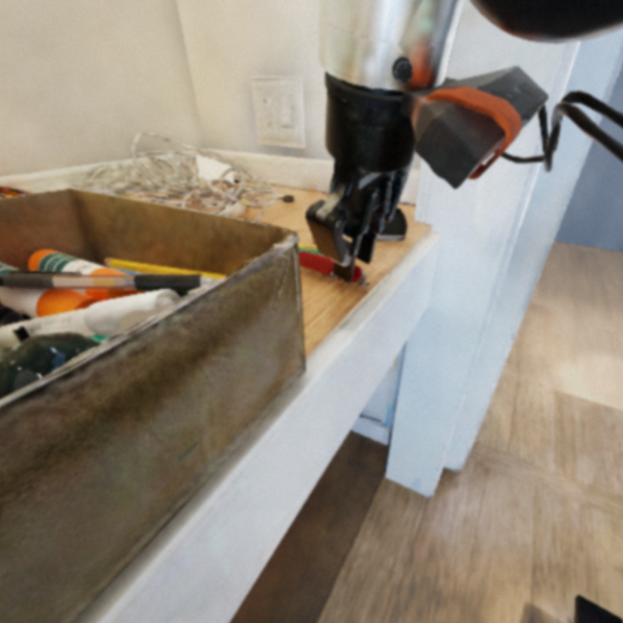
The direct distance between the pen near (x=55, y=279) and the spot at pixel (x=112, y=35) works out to 0.69 meters.
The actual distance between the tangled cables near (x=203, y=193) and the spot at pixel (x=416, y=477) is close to 0.84 meters.
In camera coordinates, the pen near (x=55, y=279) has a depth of 0.23 meters.
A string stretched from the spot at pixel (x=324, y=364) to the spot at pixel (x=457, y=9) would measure 0.24 meters.
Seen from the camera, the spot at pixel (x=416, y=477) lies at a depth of 0.86 meters.
